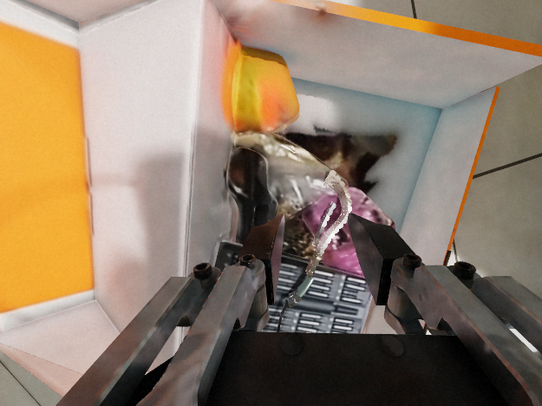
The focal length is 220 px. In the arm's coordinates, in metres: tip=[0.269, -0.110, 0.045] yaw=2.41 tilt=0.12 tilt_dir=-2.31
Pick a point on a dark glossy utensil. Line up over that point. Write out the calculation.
Dark glossy utensil: at (247, 166)
Where the gripper would land: (311, 196)
Error right in the picture ≈ -0.051 m
Error up in the picture ≈ 0.028 m
Picture right, in the arm's axes = (cos(yaw), sin(yaw)) = (cos(2.41), sin(2.41)) = (-0.744, 0.668)
Picture up, in the arm's axes = (-sin(yaw), cos(yaw)) = (-0.668, -0.744)
Move = error right * picture right + error up * picture up = -0.051 * (-0.744, 0.668) + 0.028 * (-0.668, -0.744) = (0.019, -0.055) m
New position = tip + move = (0.269, -0.110) + (0.019, -0.055) = (0.288, -0.165) m
Length of the move = sqrt(0.019^2 + (-0.055)^2) = 0.058 m
Lined up to begin with (within 0.02 m)? 0.058 >= 0.02, so no
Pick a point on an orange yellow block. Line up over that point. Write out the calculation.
Orange yellow block: at (259, 69)
Where the gripper would land: (311, 196)
Error right in the picture ≈ -0.037 m
Error up in the picture ≈ 0.093 m
Picture right, in the arm's axes = (cos(yaw), sin(yaw)) = (cos(2.41), sin(2.41)) = (-0.744, 0.668)
Picture up, in the arm's axes = (-sin(yaw), cos(yaw)) = (-0.668, -0.744)
Move = error right * picture right + error up * picture up = -0.037 * (-0.744, 0.668) + 0.093 * (-0.668, -0.744) = (-0.035, -0.094) m
New position = tip + move = (0.269, -0.110) + (-0.035, -0.094) = (0.234, -0.204) m
Length of the move = sqrt((-0.035)^2 + (-0.094)^2) = 0.100 m
Lined up to begin with (within 0.02 m)? 0.100 >= 0.02, so no
